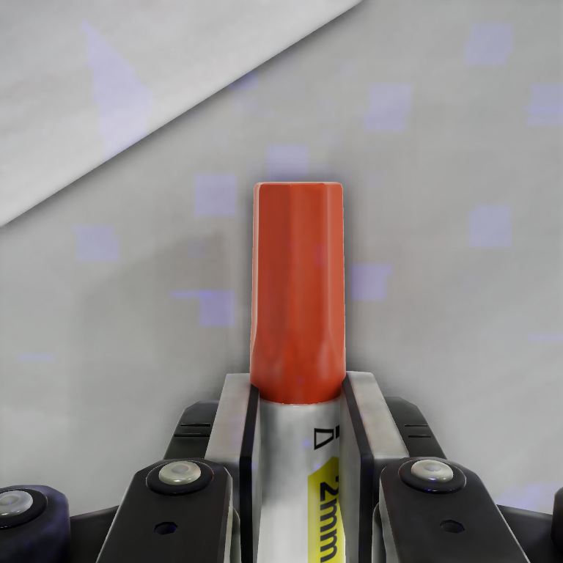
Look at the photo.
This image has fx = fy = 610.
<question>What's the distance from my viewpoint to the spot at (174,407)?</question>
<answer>~130 millimetres</answer>
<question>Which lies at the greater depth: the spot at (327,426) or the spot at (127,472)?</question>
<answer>the spot at (127,472)</answer>
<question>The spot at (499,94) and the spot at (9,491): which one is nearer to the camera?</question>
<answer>the spot at (9,491)</answer>
